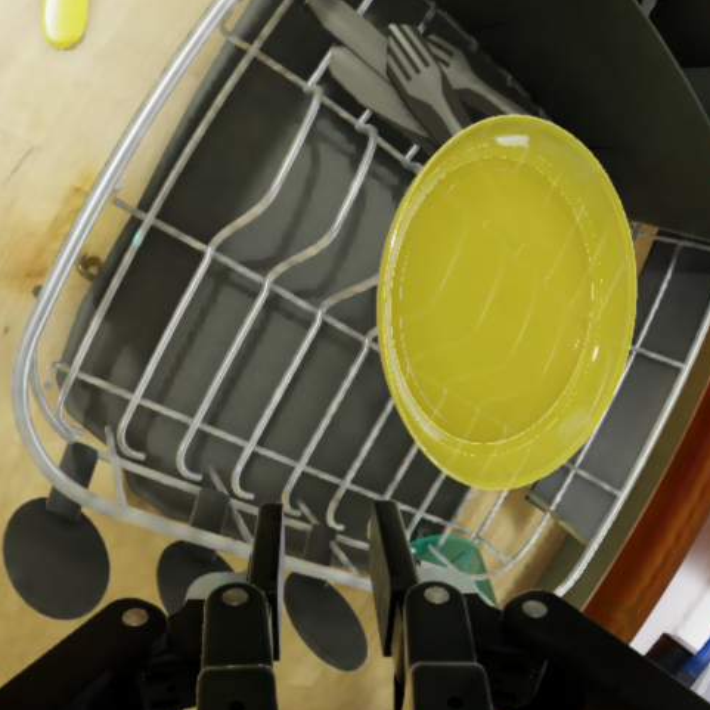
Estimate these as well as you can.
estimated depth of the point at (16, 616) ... 26.4 centimetres
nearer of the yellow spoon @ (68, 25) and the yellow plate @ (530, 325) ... the yellow spoon
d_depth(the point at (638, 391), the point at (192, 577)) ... 13.8 centimetres
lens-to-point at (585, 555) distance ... 30.4 centimetres
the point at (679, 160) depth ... 25.2 centimetres
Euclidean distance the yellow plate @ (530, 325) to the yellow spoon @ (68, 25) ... 28.0 centimetres
